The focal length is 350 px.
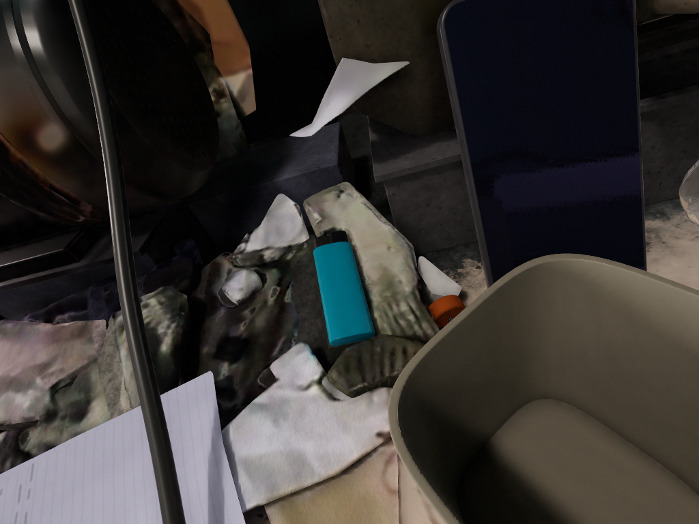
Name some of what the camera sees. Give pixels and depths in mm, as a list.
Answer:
- paper slip (342, 95): 198 mm
- blue lighter (343, 301): 198 mm

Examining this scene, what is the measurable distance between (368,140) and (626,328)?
1.275 ft

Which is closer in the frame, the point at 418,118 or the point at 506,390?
the point at 506,390

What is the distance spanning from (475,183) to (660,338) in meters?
0.097

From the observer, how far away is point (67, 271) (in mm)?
276

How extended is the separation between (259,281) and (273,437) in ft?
0.355

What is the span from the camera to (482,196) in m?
0.178

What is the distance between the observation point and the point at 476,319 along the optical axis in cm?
12.1

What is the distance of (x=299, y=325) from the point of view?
0.747ft

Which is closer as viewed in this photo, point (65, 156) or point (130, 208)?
point (65, 156)

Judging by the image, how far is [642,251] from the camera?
0.603 ft

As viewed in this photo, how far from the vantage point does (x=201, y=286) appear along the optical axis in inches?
10.85

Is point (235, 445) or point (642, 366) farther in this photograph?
point (235, 445)

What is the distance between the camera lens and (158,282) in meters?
0.276

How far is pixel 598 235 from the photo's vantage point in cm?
18.2

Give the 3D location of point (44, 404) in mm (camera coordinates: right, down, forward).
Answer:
(-196, 92, 226)

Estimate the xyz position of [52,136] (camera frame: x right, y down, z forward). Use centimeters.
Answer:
(-16.8, -7.1, 19.9)

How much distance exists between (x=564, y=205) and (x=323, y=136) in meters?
0.245
